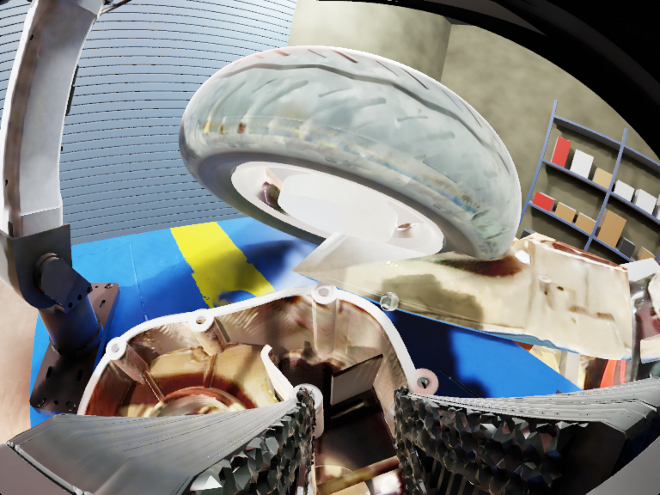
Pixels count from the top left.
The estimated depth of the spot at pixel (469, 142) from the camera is 16.1cm.
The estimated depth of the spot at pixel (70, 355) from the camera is 18.9cm.
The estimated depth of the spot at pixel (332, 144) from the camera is 16.4cm.
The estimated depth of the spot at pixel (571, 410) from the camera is 2.0cm.
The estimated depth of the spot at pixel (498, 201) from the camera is 18.5cm.
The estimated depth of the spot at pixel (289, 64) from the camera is 15.8cm.
